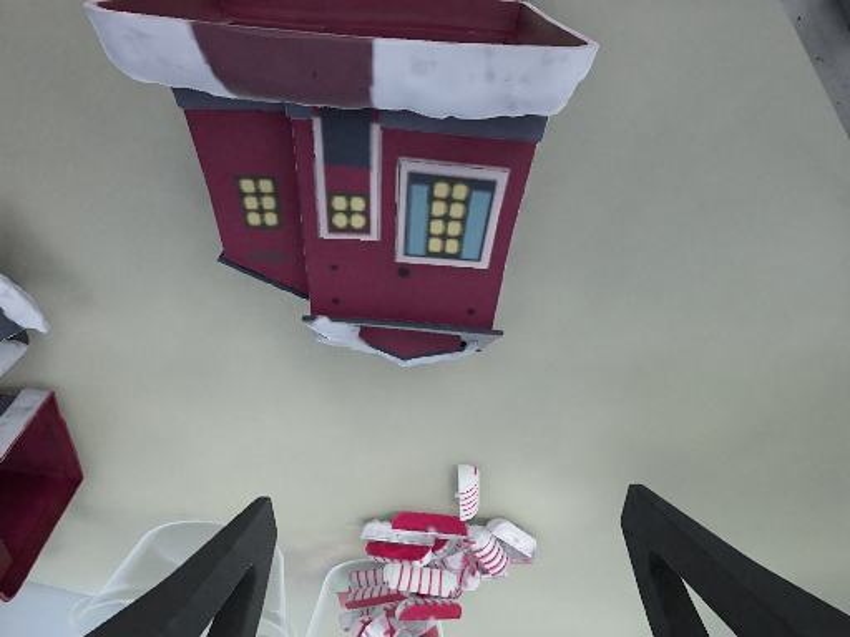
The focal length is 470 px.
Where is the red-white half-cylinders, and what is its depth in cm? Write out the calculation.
Position in the image: (425, 525)
Edges: (392, 522), (466, 529)
Apparent span = sqrt((466 - 392)^2 + (529 - 522)^2) = 74 px
True span: about 5.2 cm
Depth = focal length * true span / apparent span = 470 * 5.2 / 74 = 33.0 cm
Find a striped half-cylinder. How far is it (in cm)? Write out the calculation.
Position in the image: (424, 584)
Edges: (383, 574), (456, 585)
Apparent span = sqrt((456 - 383)^2 + (585 - 574)^2) = 74 px
True span: about 5.2 cm
Depth = focal length * true span / apparent span = 470 * 5.2 / 74 = 33.0 cm
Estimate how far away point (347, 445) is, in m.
0.27
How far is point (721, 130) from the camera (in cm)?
15.7
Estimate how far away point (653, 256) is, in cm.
19.0
